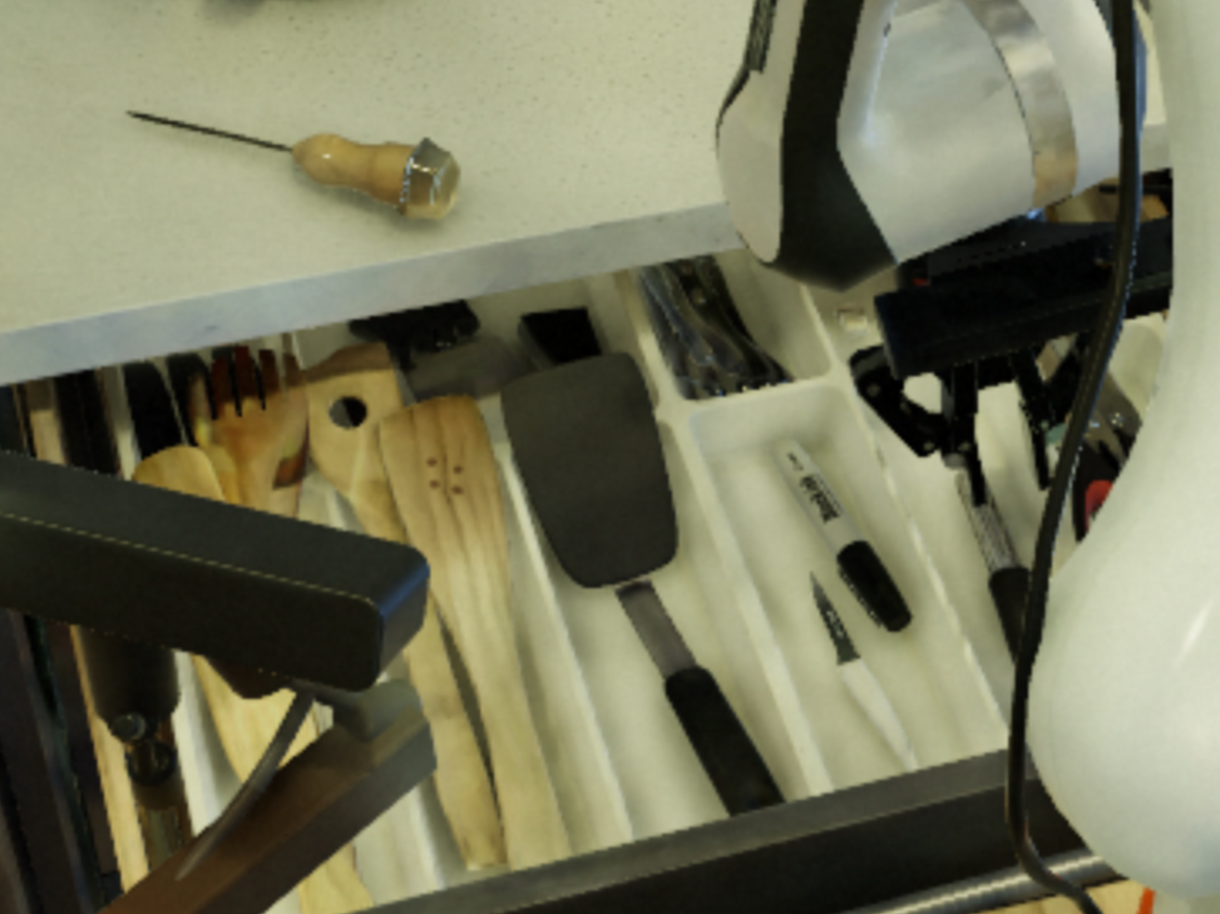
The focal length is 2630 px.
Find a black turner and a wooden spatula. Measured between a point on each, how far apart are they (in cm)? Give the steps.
Black turner: at (599, 529), depth ≈ 137.4 cm
Wooden spatula: at (435, 478), depth ≈ 134.8 cm
Offset across the image ≈ 8.7 cm
Depth offset = 137.4 - 134.8 = 2.6 cm
Straight-line distance = sqrt(offset across the image^2 + depth offset^2) = sqrt(8.7^2 + 2.6^2) = 9.1 cm
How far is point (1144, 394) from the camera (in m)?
1.489
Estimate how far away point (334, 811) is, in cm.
79.4
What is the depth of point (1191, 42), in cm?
67.2
